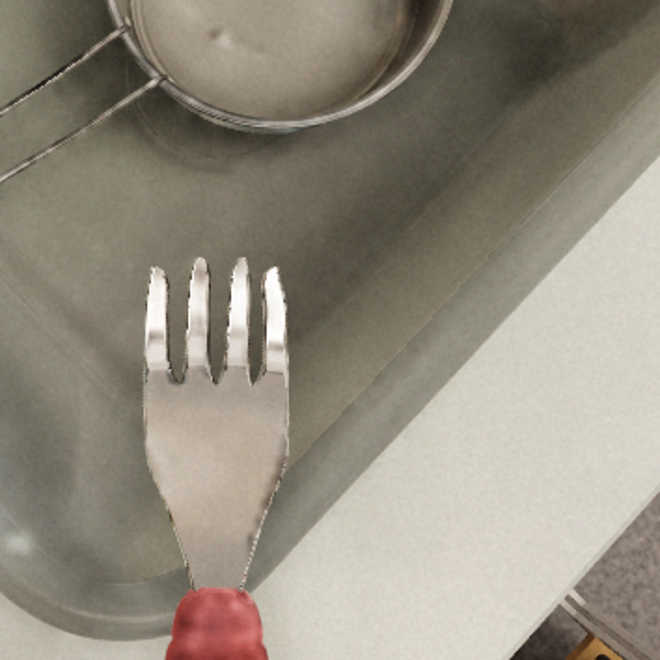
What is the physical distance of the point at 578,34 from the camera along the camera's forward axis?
0.733 ft

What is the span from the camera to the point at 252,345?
21.1 centimetres

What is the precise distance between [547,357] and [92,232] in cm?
12.9

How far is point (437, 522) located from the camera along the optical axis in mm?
156

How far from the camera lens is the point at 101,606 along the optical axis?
0.449 ft

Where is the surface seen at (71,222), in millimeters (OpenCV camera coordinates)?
(-80, -33, 199)

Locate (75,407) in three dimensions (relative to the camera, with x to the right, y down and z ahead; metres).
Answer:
(-0.070, 0.021, 0.180)

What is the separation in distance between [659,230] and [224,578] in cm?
11.8

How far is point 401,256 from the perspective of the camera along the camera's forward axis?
0.663 ft

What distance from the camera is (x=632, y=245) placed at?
16.3 cm

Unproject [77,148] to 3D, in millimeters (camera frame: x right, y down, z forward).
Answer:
(-79, -57, 198)

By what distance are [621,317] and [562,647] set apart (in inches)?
31.39

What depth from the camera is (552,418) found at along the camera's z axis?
16.0 cm

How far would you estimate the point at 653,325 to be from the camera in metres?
0.165

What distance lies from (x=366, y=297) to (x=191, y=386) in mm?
85

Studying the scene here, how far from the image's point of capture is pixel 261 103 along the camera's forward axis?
0.682 feet
